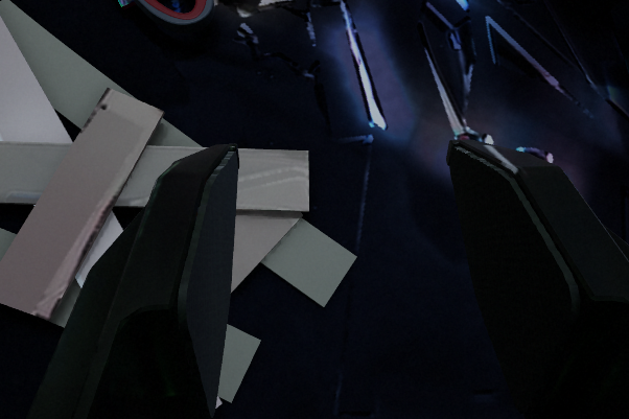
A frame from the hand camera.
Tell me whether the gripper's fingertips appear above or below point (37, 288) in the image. Above
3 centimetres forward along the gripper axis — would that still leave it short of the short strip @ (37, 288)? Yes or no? Yes
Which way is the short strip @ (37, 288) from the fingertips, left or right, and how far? 13.1 centimetres to the left
